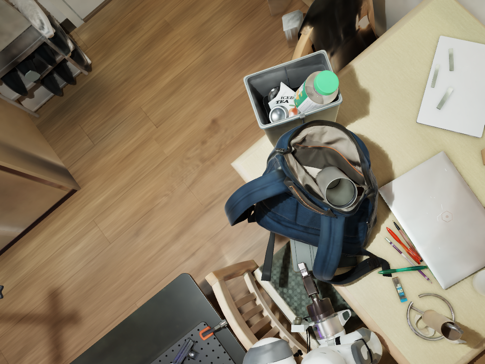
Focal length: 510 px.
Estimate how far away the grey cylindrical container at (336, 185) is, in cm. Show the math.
True span ~ 7.7 cm
Endpoints: (324, 198), (346, 176)
Span in pixels = sqrt((346 - 324)**2 + (198 - 176)**2) = 31 px
Depth = focal length * true span / span in pixels = 510 * 7.7 / 31 = 126.7 cm
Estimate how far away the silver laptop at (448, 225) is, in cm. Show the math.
True span ~ 34.5 cm
Endpoints: (411, 169), (477, 270)
Span in pixels = sqrt((477 - 411)**2 + (270 - 169)**2) = 121 px
Depth = focal length * true span / span in pixels = 510 * 34.5 / 121 = 145.4 cm
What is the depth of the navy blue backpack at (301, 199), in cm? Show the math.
True span ~ 41.8 cm
Endpoints: (283, 133), (323, 281)
Span in pixels = sqrt((323 - 283)**2 + (281 - 133)**2) = 153 px
Depth = focal length * true span / span in pixels = 510 * 41.8 / 153 = 139.3 cm
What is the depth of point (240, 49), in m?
2.56
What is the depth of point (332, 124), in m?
1.31
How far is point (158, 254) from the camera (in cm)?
244.2
